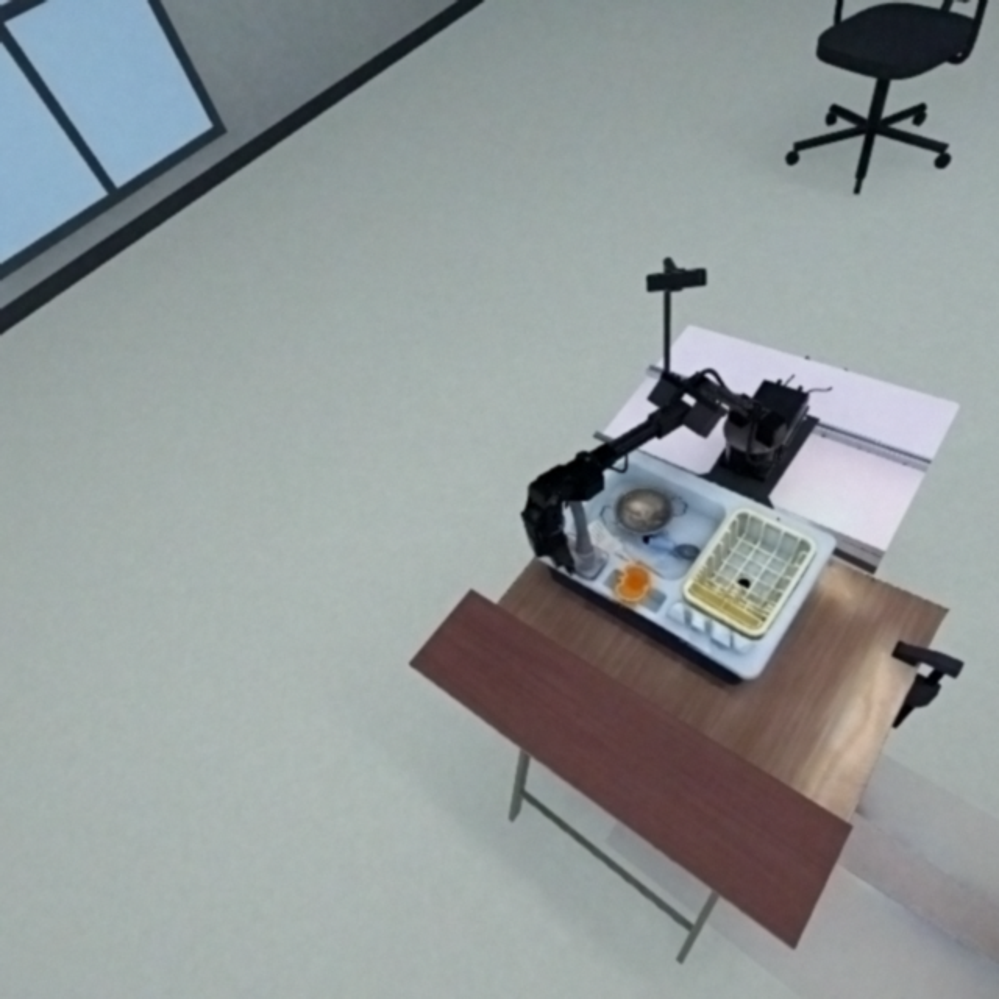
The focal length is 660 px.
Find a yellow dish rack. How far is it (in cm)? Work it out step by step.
Pixel: (746, 620)
Edge pixels: (710, 544), (789, 594)
Size in pixels = sqrt((789 - 710)**2 + (594 - 544)**2) = 93 px
Real size ~ 13.2 cm
Depth = focal length * real size / size in pixels = 660 * 13.2 / 93 = 93.7 cm
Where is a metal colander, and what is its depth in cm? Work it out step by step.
Pixel: (642, 508)
Edge pixels: (635, 533), (652, 487)
Size in pixels = sqrt((652 - 635)**2 + (533 - 487)**2) = 49 px
Real size ~ 8.8 cm
Depth = focal length * real size / size in pixels = 660 * 8.8 / 49 = 118.5 cm
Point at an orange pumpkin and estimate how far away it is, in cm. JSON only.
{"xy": [640, 581], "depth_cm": 99.6}
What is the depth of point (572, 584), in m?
1.09
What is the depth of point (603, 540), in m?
1.14
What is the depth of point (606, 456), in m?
0.89
